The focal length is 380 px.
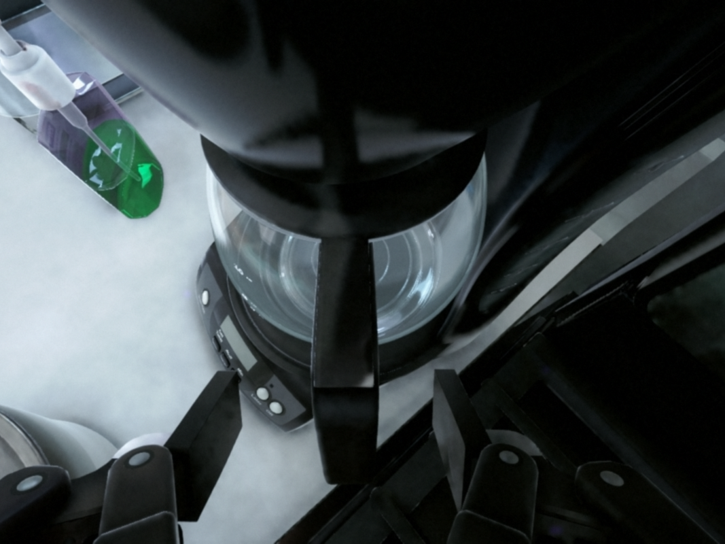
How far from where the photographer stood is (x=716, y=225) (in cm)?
17.5

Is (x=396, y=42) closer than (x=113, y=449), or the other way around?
(x=396, y=42)

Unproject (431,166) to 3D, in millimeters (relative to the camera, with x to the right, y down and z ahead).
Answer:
(24, -38, 134)

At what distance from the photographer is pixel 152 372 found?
292mm

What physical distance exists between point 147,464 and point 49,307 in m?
0.32

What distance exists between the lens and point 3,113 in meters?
0.32

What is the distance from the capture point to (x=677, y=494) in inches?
9.24

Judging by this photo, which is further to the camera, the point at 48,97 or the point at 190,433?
the point at 48,97

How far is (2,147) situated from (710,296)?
566mm

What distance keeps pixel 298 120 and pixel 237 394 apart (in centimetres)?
9.4

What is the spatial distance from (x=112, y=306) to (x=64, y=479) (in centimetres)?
27.8

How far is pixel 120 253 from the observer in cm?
32.9

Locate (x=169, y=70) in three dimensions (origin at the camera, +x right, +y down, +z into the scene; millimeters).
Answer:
(-31, -33, 61)

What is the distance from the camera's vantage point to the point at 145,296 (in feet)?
1.03

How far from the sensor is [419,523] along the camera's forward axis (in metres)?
0.25

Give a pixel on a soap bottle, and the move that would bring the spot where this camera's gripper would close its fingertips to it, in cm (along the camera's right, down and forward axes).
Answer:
(97, 134), offset (-17.8, -13.8, 13.0)

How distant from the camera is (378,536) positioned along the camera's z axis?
0.23 metres

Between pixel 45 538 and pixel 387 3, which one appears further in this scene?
pixel 45 538
